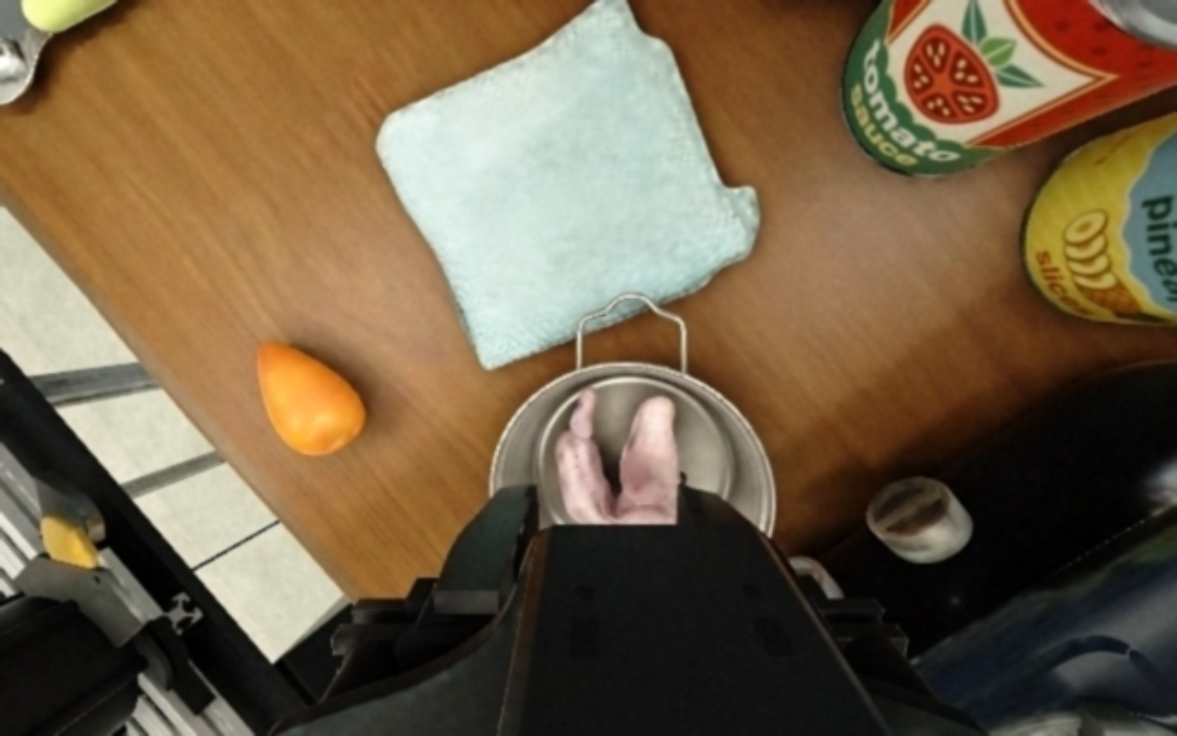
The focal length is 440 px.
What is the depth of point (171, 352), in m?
0.209
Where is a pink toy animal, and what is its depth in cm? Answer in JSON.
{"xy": [583, 473], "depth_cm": 17.0}
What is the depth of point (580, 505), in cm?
17.1
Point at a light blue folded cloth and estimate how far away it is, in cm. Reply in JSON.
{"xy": [521, 218], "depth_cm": 16.8}
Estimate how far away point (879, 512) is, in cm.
15.1
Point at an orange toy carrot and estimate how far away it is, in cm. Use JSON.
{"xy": [328, 416], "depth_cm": 17.1}
